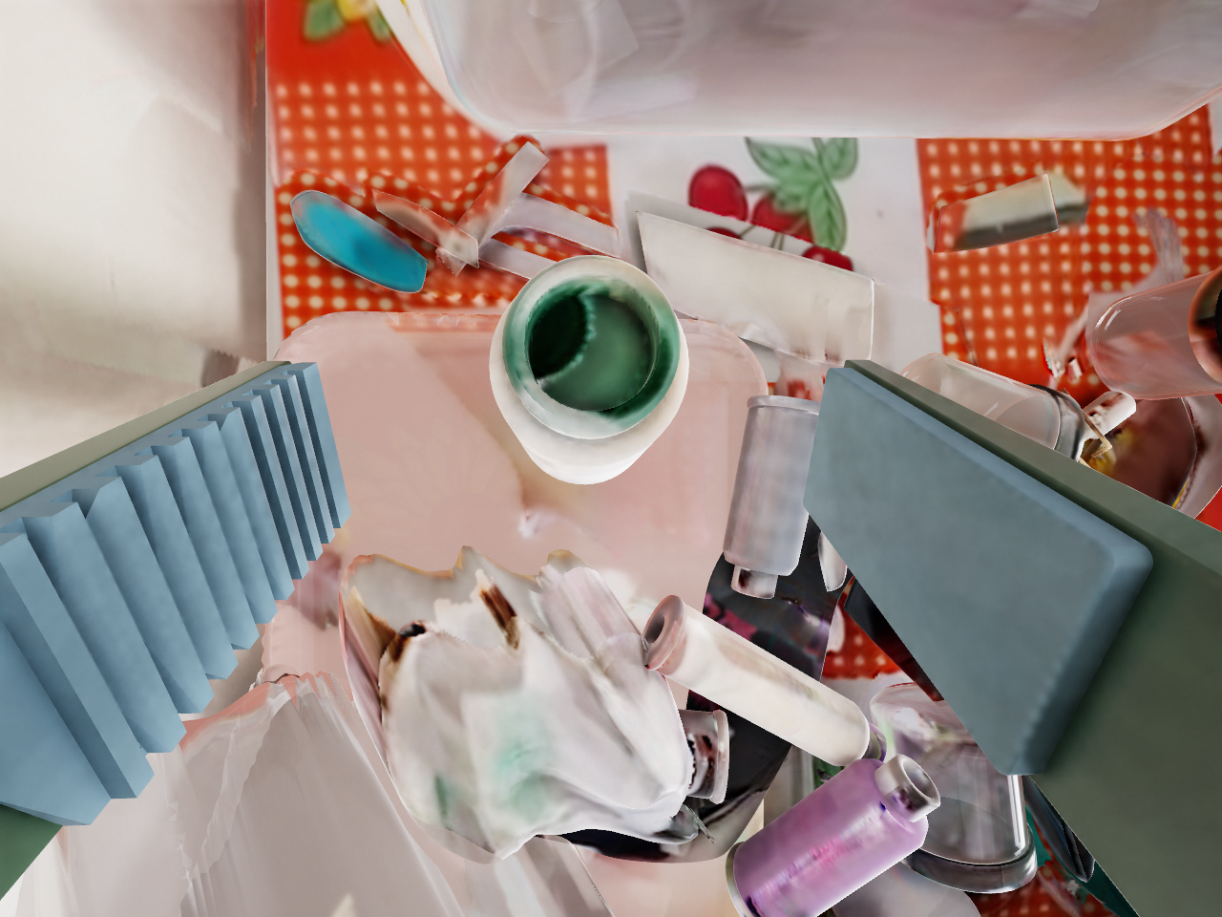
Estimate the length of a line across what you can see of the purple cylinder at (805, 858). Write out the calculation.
Physical span ≈ 7.2 cm
Endpoints: (734, 906), (928, 776)
Apparent span = √((928 − 734)² + (906 − 776)²) = 234 px
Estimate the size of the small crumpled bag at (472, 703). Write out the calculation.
Physical span ≈ 9.2 cm
Endpoints: (359, 712), (670, 688)
Apparent span = √((670 − 359)² + (712 − 688)²) = 312 px
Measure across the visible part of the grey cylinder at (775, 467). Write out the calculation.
Physical span ≈ 6.4 cm
Endpoints: (754, 596), (788, 396)
Apparent span = √((788 − 754)² + (596 − 396)²) = 203 px
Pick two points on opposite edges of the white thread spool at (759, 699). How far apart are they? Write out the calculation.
Physical span ≈ 2.1 cm
Endpoints: (747, 720), (783, 661)
Apparent span = √((783 − 747)² + (720 − 661)²) = 69 px
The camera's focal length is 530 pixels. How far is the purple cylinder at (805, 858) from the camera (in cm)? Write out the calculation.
Depth = focal length × physical span / apparent span = 530 × 7.2 / 234 = 16.3 cm
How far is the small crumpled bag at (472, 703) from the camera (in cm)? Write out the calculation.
Depth = focal length × physical span / apparent span = 530 × 9.2 / 312 = 15.6 cm
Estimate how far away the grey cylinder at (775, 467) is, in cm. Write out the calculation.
Depth = focal length × physical span / apparent span = 530 × 6.4 / 203 = 16.7 cm
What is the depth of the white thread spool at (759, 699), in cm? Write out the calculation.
Depth = focal length × physical span / apparent span = 530 × 2.1 / 69 = 16.1 cm
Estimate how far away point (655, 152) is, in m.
0.19
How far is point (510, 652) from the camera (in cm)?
15.5
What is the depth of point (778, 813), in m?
0.19
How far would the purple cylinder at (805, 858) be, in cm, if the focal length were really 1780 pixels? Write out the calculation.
Depth = focal length × physical span / apparent span = 1780 × 7.2 / 234 = 54.8 cm
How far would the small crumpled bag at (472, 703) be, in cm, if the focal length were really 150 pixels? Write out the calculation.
Depth = focal length × physical span / apparent span = 150 × 9.2 / 312 = 4.4 cm
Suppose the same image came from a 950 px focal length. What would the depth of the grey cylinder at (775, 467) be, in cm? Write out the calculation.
Depth = focal length × physical span / apparent span = 950 × 6.4 / 203 = 30.0 cm
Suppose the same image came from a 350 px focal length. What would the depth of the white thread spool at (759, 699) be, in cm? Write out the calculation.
Depth = focal length × physical span / apparent span = 350 × 2.1 / 69 = 10.7 cm
